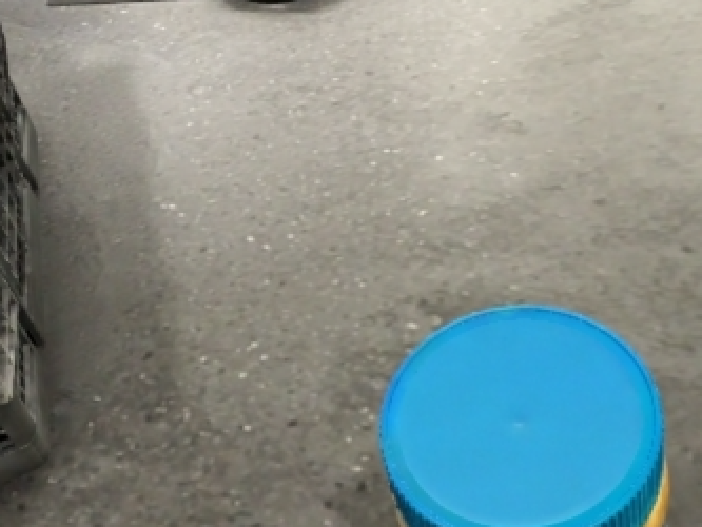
For this image, determine the depth of the point at (671, 313). In mm, please. Format: JSON
=> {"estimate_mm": 485}
Range to the point at (397, 346) (mm)? Format: JSON
=> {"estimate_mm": 499}
How far does the point at (656, 488) lie from the point of view of this shot (mm)? Format: JSON
=> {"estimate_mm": 311}
Which is the far one, the point at (150, 433) or the point at (76, 173)? Format: JSON
=> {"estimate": "point at (76, 173)"}
What distance separates the point at (213, 466) from the camera (mm)? Format: JSON
=> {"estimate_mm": 479}
Using depth, how far is the point at (397, 346) from the point at (213, 466) (mm)? Format: JSON
=> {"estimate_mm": 86}
